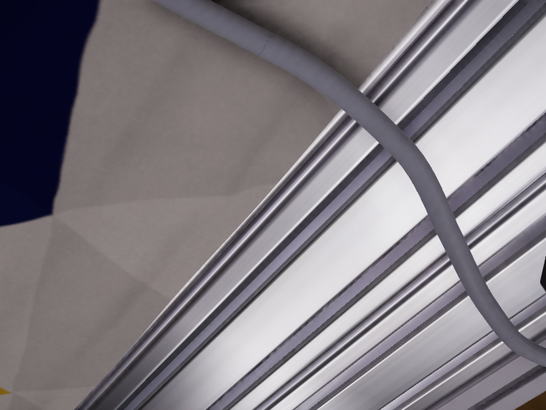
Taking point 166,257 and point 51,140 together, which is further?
point 166,257

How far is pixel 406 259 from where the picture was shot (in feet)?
0.846

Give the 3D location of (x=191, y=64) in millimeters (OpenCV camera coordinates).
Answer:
(-26, -45, 194)

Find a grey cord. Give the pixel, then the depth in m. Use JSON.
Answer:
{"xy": [382, 124], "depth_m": 0.193}

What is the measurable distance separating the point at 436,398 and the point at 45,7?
269 mm

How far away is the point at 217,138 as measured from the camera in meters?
0.212

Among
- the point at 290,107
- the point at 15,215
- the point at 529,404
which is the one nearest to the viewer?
the point at 290,107

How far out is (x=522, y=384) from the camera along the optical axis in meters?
0.324

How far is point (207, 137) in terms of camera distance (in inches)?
8.32

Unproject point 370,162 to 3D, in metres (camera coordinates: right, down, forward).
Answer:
(0.038, -0.016, 0.236)

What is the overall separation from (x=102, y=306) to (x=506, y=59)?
189mm

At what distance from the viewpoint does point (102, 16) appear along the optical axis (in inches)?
7.12

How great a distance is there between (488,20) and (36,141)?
0.502 ft

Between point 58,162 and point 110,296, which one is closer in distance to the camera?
point 58,162

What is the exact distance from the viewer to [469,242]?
255mm

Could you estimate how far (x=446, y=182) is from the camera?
232 mm

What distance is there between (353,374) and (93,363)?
5.21 inches

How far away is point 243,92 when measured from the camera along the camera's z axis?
7.89 inches
